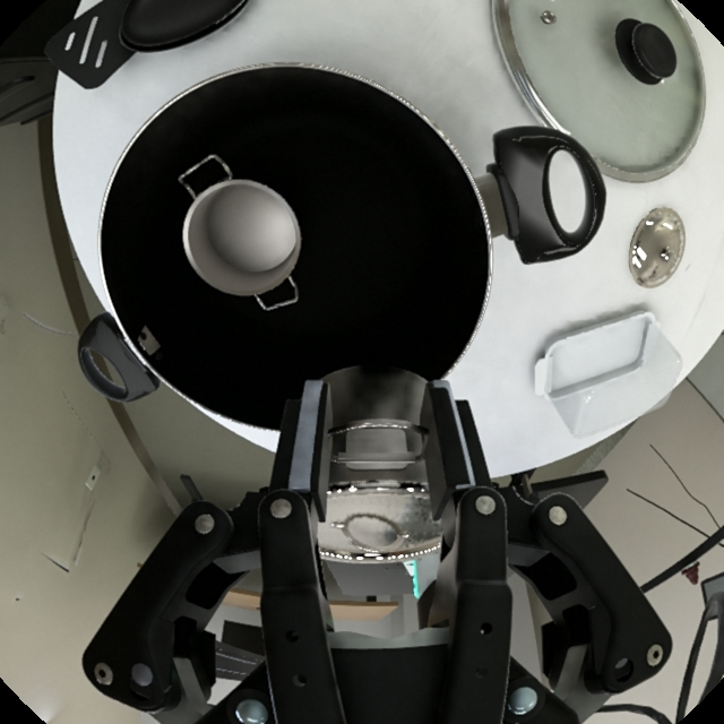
1. Could you check if the clear rectangular container at pixel (601, 363) is closer to the camera than 20cm? (Y/N)
N
2. Could you check if the spot at pixel (363, 377) is closer to the camera than 20cm? (Y/N)
Y
3. Could you check if the small steel pot at pixel (232, 235) is closer to the camera than 10cm? (Y/N)
N
4. Could you check if the steel pot lid at pixel (652, 240) is closer to the camera than 50cm? (Y/N)
Y
5. Could you check if the spot at pixel (417, 570) is closer to the camera than 42cm? (Y/N)
N
6. Could you check if the spot at pixel (105, 494) is closer to the camera than 53cm? (Y/N)
N
7. Is the spot at pixel (689, 425) more than 80cm from where the picture was taken? (Y/N)
Y
